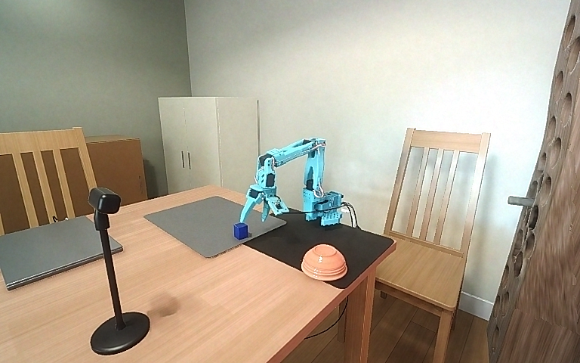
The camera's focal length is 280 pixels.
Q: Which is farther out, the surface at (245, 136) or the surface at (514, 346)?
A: the surface at (245, 136)
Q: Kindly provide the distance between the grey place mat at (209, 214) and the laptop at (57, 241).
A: around 39.9 centimeters
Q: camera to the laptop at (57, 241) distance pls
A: around 73.1 centimeters
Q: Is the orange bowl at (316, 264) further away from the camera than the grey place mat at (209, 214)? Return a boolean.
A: false
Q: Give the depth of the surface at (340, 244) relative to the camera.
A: around 75.8 centimeters
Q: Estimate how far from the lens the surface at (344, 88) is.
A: around 180.8 centimeters
